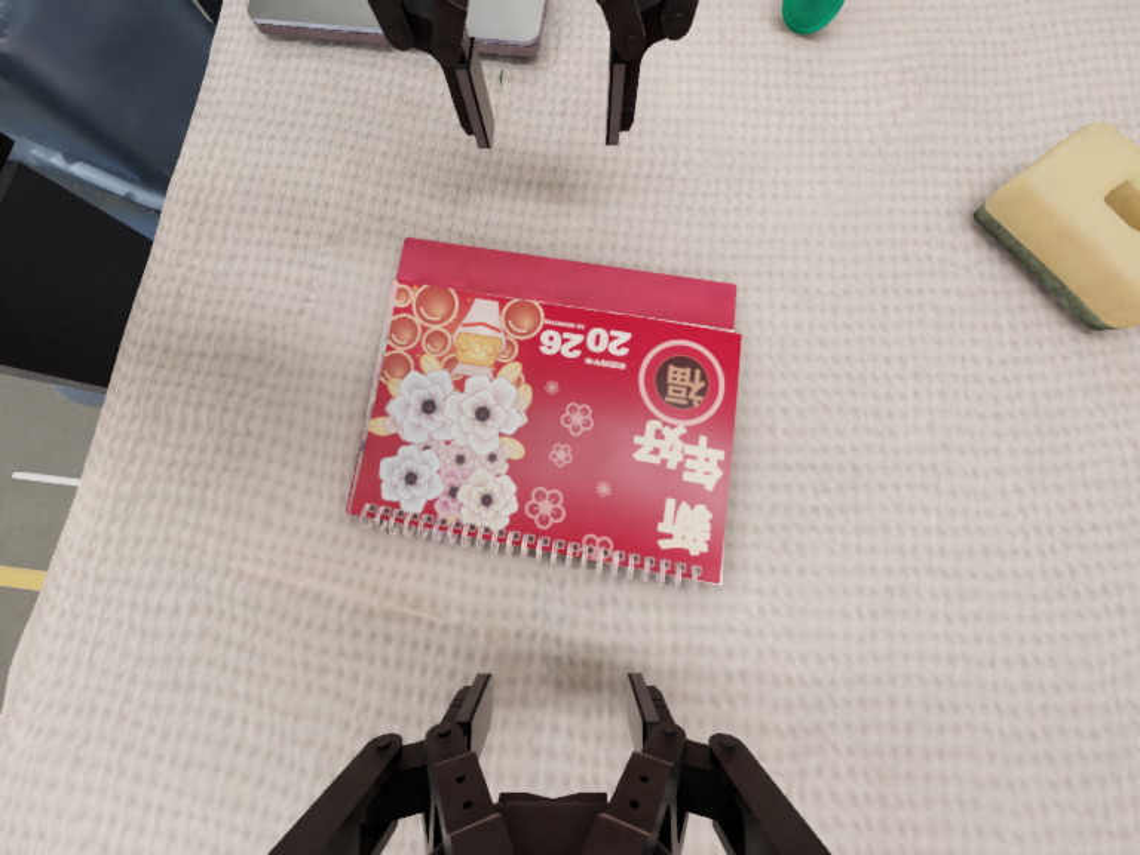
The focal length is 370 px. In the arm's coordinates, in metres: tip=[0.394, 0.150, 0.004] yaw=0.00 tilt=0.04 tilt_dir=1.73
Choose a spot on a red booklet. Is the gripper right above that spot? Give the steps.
Red booklet: pixel (613, 382)
Spot straight below the gripper: (561, 665)
Offset right in the picture ~ 0.030 m
Offset up in the picture ~ 0.153 m
Picture right, in the arm's axes = (cos(yaw), sin(yaw)) = (cos(0.00), sin(0.00)) = (1.000, 0.000)
Picture up, in the arm's axes = (-sin(yaw), cos(yaw)) = (0.000, 1.000)
Move = offset right * picture right + offset up * picture up = 0.030 * (1.000, 0.000) + 0.153 * (0.000, 1.000) = (0.030, 0.153) m
Target = tip + move = (0.394, 0.150) + (0.030, 0.153) = (0.424, 0.303) m
Length of the move = sqrt(0.030**2 + 0.153**2) = 0.156 m
Lined up (within 0.02 m)? 0.156 >= 0.02, so no
